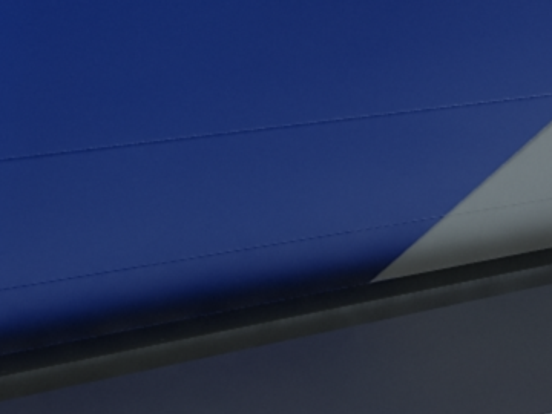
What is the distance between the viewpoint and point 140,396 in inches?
24.45

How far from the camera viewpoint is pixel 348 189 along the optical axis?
478 millimetres

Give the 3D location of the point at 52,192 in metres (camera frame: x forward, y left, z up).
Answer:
(0.378, 0.092, 0.006)

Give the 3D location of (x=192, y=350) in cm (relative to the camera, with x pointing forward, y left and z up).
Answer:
(60.7, 5.5, -9.4)

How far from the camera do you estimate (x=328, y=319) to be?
639mm

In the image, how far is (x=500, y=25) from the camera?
1.162ft

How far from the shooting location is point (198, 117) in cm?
35.2

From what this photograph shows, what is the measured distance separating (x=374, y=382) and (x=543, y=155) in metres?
0.237

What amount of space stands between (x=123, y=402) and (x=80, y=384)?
0.103 feet

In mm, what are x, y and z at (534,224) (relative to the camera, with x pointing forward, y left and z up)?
(658, -183, -12)

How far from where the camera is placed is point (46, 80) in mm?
296

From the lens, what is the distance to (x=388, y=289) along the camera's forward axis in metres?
0.626

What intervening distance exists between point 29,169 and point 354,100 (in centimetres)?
13.4

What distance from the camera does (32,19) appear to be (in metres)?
0.263

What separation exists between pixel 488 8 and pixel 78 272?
253 mm

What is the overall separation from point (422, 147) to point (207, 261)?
144mm

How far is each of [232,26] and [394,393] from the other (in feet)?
1.442

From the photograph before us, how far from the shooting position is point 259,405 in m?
0.644
